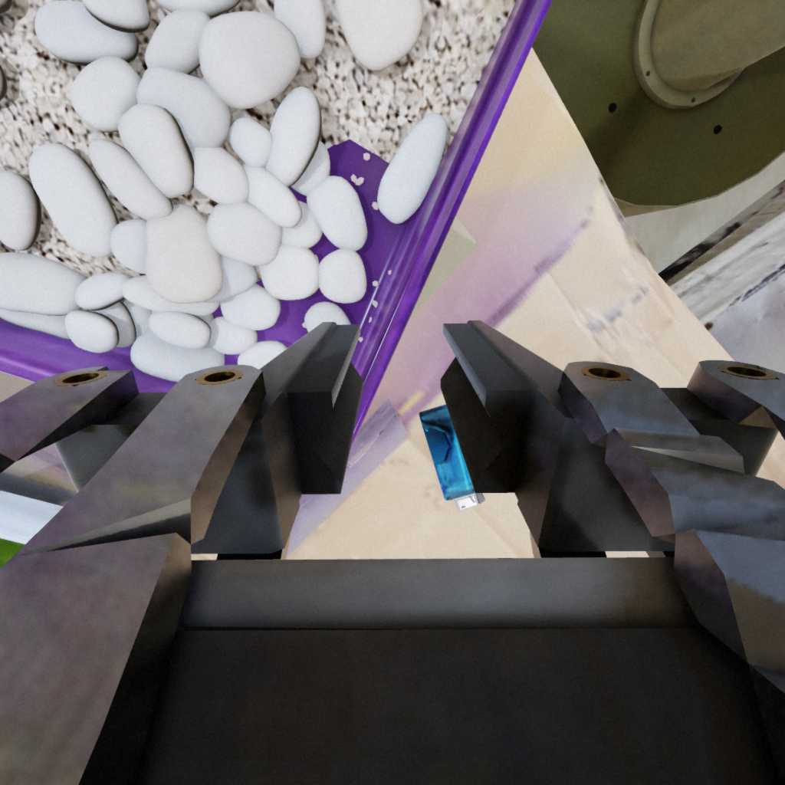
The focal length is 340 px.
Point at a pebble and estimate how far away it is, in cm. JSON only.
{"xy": [178, 264], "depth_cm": 15.4}
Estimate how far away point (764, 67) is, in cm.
53.5
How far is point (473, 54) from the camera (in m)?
0.14
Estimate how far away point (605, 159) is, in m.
0.57
